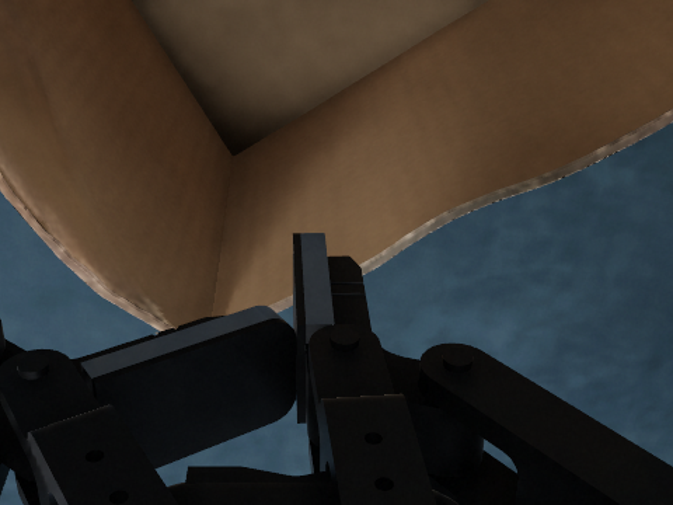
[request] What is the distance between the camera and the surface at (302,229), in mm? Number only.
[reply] 315
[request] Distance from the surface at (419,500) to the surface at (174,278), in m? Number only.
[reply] 0.19
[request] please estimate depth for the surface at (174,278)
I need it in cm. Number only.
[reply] 30
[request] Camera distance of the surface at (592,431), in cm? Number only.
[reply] 14
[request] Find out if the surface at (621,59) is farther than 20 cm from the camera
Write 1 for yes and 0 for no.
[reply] 1
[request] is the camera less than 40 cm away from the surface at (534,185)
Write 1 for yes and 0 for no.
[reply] 1
